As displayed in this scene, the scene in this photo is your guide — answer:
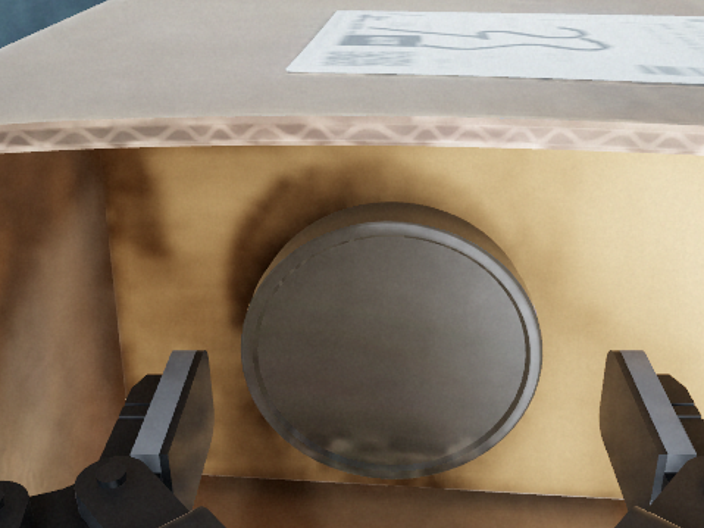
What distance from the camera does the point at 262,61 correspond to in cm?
14.3

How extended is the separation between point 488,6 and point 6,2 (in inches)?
5.56

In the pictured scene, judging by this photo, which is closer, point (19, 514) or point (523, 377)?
point (19, 514)

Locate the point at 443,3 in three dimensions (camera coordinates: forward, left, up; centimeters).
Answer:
(21.3, -2.2, 6.4)

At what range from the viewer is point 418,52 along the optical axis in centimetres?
14.8

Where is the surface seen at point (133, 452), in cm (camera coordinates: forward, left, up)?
(15.3, 3.8, -3.3)

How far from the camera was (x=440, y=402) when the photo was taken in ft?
0.692

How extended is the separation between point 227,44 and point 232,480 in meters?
0.135

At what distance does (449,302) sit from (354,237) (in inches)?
1.06

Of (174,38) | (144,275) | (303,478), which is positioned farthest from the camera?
(303,478)

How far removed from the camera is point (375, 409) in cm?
21.3

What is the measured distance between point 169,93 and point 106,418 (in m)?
0.142

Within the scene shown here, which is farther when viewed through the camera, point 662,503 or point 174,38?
point 174,38

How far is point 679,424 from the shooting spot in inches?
6.17

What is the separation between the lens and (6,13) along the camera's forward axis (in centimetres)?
25.6

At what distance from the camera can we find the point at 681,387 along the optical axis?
0.571 feet

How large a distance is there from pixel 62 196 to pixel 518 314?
4.21 inches

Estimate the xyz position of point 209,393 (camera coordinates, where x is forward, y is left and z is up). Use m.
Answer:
(0.188, 0.031, -0.028)

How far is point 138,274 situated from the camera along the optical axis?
21.6 cm

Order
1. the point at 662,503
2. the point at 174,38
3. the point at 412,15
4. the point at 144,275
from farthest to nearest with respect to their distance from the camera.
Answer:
the point at 144,275
the point at 412,15
the point at 174,38
the point at 662,503

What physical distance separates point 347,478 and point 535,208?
93mm

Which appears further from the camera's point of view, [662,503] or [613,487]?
[613,487]

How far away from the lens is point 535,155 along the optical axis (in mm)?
196
